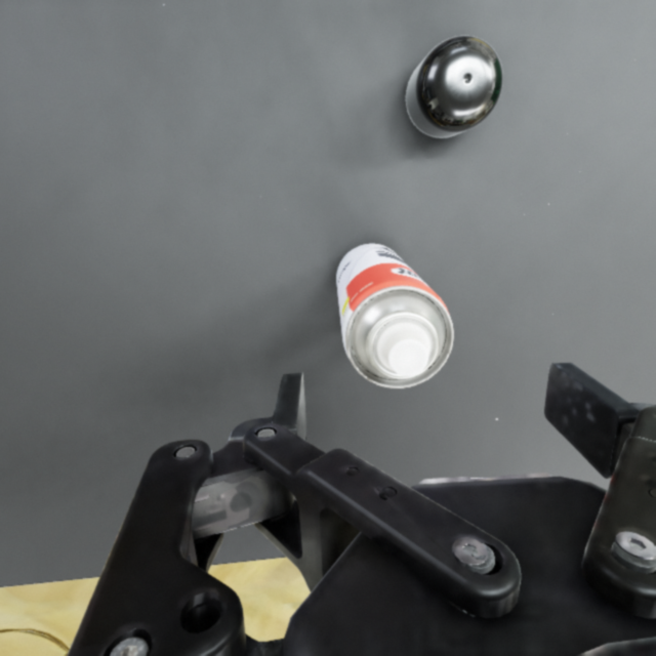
Q: Depth estimate for the black lid at (469,92), please. I need it in centimeters.
A: About 25.1 centimeters
Q: Depth estimate for pixel (306,346), please. I need it in centimeters.
A: About 35.6 centimeters
Q: Depth estimate for pixel (211,489), please. I need it in centimeters.
A: About 10.2 centimeters
Q: Depth estimate for pixel (577,476), please. I need it in centimeters.
A: About 39.6 centimeters
Q: Depth estimate for pixel (562,119), please. I need it in centimeters.
A: About 30.4 centimeters
Q: Depth estimate for pixel (83,246), please. I need it in centimeters.
A: About 32.9 centimeters
Q: Less than 10 centimeters between the lens and pixel (559,567)? Return a boolean.
A: True
Q: camera to pixel (376,529) distance pls
I need it in centimeters.
A: About 7.5 centimeters
